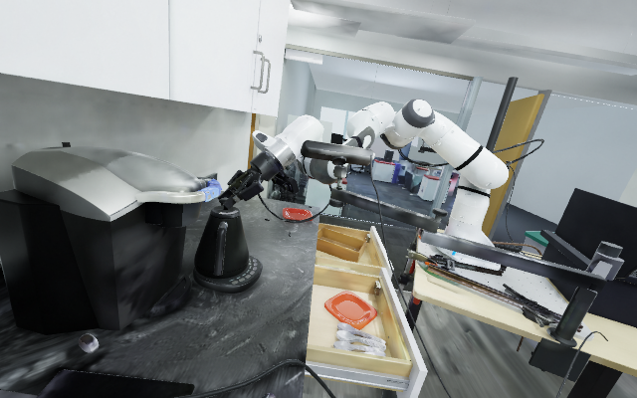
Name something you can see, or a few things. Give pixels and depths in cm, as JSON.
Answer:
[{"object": "power cord", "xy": [262, 375], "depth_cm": 44.8}, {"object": "cabinet door", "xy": [225, 33], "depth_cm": 56.2}, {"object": "coffee maker", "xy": [108, 206], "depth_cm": 41.2}, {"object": "red plate", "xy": [354, 316], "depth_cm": 85.3}, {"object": "kettle lid", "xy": [224, 214], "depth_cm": 63.7}]

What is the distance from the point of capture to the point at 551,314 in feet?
2.294

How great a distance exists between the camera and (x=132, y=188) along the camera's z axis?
45.3 centimetres

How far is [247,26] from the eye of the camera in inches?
26.84

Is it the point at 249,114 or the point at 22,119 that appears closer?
the point at 22,119

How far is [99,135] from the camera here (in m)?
0.644

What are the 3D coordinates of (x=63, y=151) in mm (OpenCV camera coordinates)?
(-484, -90, 470)

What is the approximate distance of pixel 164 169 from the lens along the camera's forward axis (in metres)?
0.477

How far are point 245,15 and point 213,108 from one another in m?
0.681

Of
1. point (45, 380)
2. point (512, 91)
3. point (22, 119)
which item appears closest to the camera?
point (45, 380)

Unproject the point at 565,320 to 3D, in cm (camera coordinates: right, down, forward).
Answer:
(64.2, 31.7, 64.4)

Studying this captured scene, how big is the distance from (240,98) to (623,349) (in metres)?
1.239

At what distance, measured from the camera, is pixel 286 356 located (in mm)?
502

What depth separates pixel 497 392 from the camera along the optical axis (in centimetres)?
145.4

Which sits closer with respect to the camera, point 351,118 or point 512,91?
point 351,118

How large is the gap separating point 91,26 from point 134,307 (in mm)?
500

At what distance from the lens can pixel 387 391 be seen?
1258 millimetres

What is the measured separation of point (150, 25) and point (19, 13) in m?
0.165
